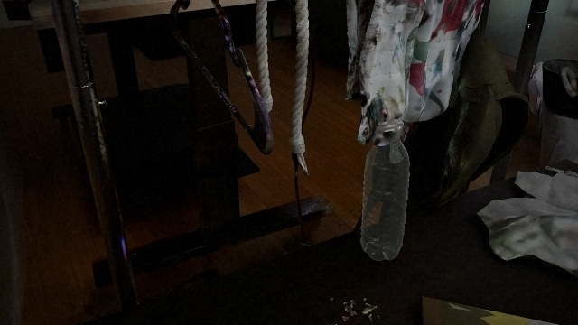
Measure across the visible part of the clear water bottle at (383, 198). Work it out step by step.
Actual size ≈ 5.8 cm
Endpoints: (363, 197), (407, 200)
Size in pixels = √((407 - 363)² + (200 - 197)²) = 44 px
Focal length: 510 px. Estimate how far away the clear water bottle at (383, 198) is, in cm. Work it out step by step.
Distance = focal length × actual size / size in pixels = 510 × 5.8 / 44 = 67.2 cm
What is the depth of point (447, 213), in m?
0.816
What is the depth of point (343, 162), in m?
1.895
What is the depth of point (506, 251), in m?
0.708
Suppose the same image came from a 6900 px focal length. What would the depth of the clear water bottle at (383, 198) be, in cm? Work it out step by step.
Distance = focal length × actual size / size in pixels = 6900 × 5.8 / 44 = 909.5 cm
